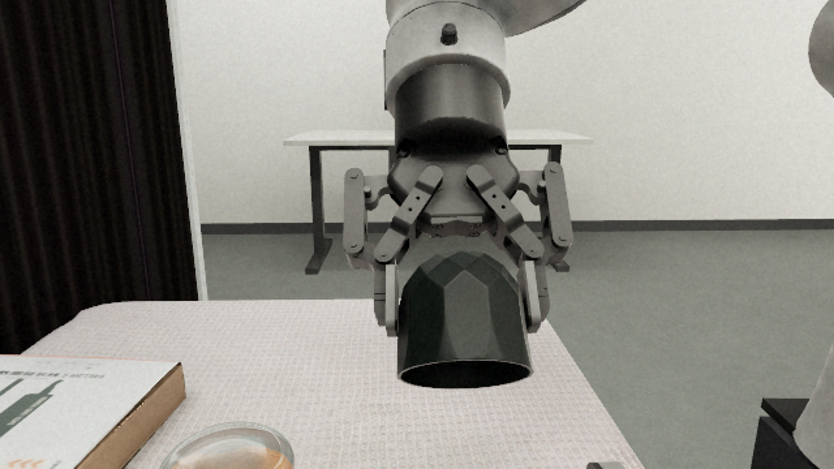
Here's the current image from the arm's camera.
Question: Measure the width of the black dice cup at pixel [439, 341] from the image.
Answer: about 69 millimeters

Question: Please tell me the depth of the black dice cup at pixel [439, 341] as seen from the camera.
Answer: about 273 millimeters

